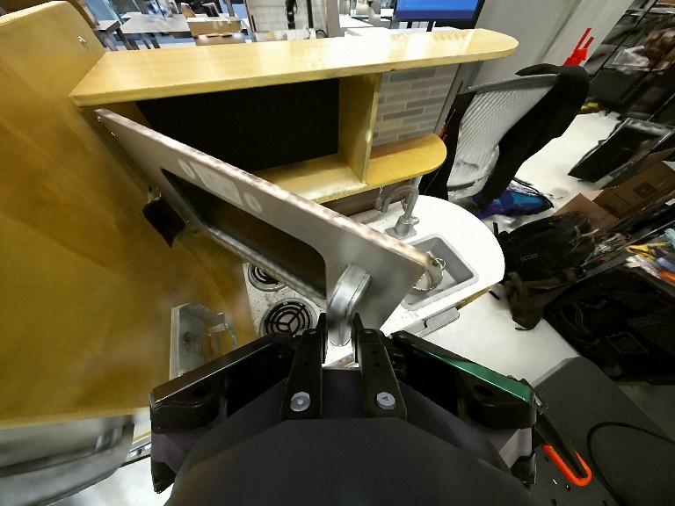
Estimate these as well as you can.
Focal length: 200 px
From the look of it, the microwave door near [269, 226] is 17.2 cm from the camera.
Checking the spot at [5, 282] against the backpack near [525, 295], the one with less depth is the spot at [5, 282].
Looking through the camera, the spot at [54, 306] is about 10.8 cm away.
The actual distance between the spot at [287, 169] and the microwave door near [269, 226] is close to 28.6 cm.
From the look of it, the spot at [636, 481] is 23.8 cm from the camera.
The distance between the camera and the spot at [385, 265] comes out to 10.8 cm.
